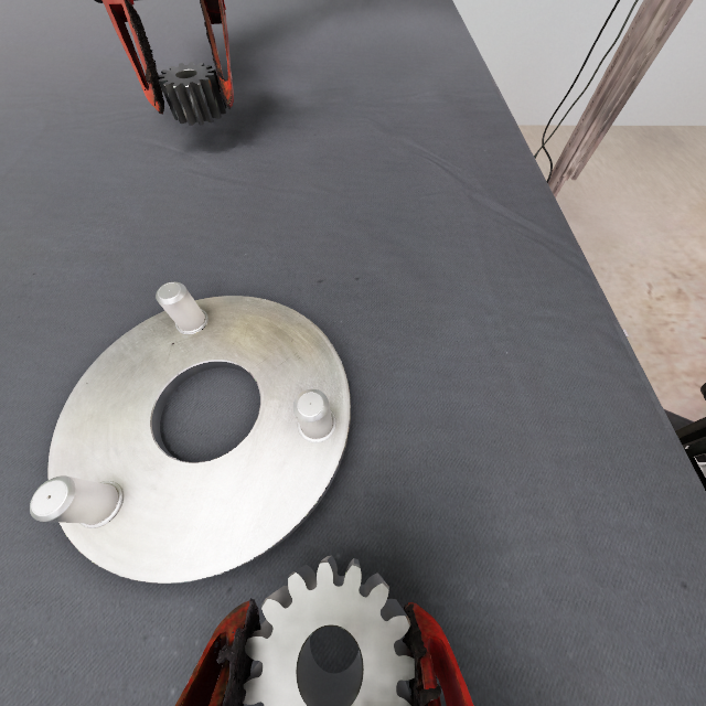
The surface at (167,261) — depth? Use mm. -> About 211 millimeters
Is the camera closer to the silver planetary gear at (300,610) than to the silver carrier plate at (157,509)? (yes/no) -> Yes
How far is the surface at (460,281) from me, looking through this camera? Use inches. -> About 8.0 inches
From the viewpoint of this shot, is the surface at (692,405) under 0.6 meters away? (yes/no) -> No
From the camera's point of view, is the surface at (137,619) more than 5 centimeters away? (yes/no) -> Yes
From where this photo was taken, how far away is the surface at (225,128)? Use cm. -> About 29.7 centimeters
